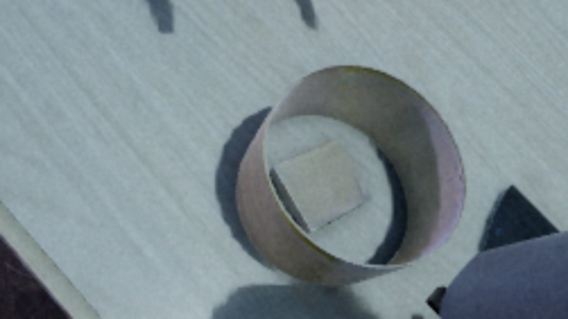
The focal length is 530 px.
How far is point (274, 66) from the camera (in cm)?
35.4
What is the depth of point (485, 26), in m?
0.435
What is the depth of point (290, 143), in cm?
33.4
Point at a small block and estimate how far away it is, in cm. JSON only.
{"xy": [306, 188], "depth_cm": 31.3}
